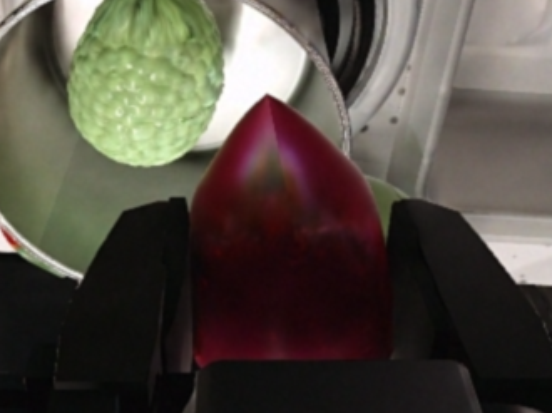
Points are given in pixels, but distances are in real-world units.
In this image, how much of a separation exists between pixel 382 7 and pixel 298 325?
142mm

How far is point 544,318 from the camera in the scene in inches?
18.84

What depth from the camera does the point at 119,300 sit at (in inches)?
4.58

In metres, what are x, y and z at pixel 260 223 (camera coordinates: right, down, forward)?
(-0.003, 0.003, 0.122)

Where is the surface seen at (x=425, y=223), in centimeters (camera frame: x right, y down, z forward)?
(2.7, 0.3, 13.8)

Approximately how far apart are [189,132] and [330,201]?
0.089 m

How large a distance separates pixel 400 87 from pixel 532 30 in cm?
9.3

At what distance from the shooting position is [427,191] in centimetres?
29.4

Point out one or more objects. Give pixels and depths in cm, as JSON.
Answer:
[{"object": "green bumpy produce", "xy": [143, 56], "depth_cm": 18.5}]

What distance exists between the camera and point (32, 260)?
27.1 centimetres

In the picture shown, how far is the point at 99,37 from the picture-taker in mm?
188

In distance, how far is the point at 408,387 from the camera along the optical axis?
0.077 metres

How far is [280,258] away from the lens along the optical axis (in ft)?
0.401

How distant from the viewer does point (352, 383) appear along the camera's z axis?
77 mm
